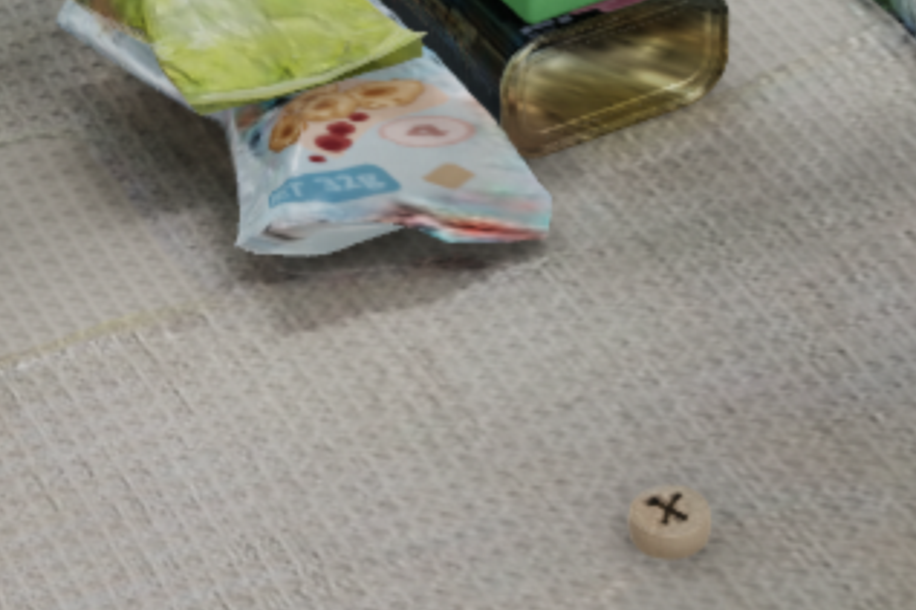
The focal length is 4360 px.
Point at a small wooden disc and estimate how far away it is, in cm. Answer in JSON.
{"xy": [674, 524], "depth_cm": 132.7}
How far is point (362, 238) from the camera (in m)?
1.458
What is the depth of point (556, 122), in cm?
149.9
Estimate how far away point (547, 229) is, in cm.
145.5
